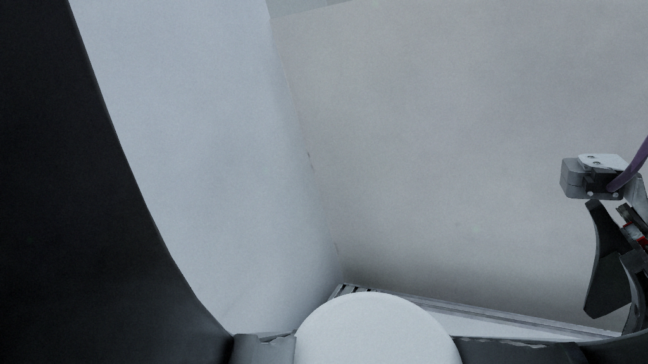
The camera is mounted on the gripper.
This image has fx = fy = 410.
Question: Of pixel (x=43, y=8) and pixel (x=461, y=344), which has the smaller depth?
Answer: pixel (x=43, y=8)

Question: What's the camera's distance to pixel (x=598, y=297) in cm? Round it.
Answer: about 42 centimetres

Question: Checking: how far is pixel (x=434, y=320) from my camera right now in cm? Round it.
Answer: about 10 centimetres

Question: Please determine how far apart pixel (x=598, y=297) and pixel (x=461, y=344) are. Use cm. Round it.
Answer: about 42 centimetres

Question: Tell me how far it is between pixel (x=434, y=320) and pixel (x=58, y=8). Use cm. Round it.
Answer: about 10 centimetres

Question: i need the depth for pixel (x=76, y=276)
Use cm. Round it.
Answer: about 2 centimetres

